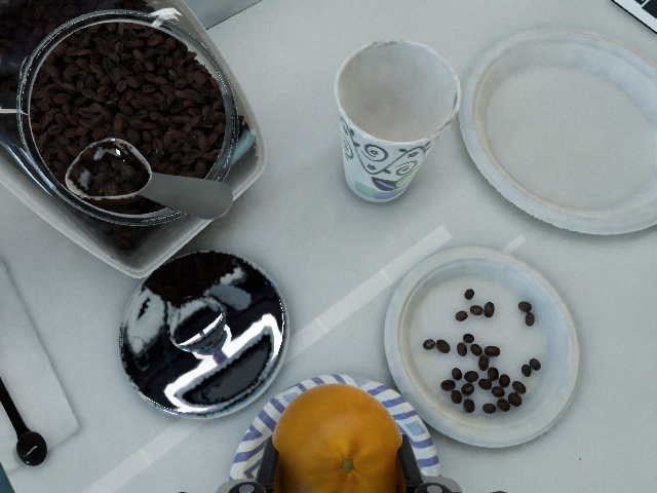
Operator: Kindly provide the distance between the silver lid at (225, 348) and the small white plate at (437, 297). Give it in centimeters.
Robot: About 17.6 centimeters, straight-line.
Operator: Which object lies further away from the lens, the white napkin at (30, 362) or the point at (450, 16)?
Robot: It's the point at (450, 16).
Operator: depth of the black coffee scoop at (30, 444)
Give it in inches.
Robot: It's roughly 13.2 inches from the lens.
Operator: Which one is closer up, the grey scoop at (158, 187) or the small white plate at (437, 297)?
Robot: Should be the grey scoop.
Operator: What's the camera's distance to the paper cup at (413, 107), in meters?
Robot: It's about 0.384 meters away.
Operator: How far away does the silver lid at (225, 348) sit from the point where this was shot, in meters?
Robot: About 0.350 meters.
